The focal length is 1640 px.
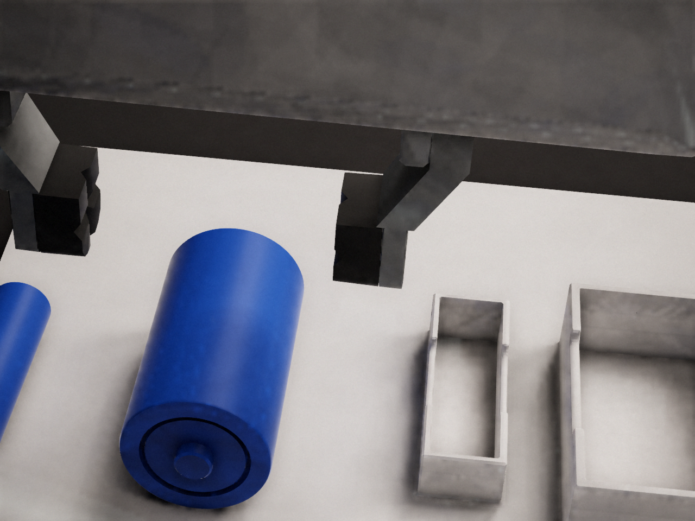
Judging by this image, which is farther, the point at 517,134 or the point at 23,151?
the point at 23,151

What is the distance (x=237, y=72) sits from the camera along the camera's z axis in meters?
0.295

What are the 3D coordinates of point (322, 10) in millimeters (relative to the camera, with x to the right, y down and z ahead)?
(-4, -44, 286)

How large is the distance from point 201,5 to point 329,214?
0.156 metres

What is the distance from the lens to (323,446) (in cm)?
37.4

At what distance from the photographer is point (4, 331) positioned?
37.7cm

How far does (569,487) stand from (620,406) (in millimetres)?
43

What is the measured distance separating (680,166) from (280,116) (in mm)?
203

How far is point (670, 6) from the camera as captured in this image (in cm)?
27.9

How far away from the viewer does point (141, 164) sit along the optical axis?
0.452 meters

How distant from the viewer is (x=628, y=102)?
11.47 inches

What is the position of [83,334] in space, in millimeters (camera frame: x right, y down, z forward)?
(-64, 18, 399)

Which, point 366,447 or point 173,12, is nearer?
point 173,12

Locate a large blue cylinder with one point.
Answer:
(211, 360)

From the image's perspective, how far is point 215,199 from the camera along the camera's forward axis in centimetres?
44.2

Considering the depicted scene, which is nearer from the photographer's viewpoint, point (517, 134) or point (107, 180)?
point (517, 134)

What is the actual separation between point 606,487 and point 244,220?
13.7 cm

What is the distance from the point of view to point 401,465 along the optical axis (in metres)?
0.371
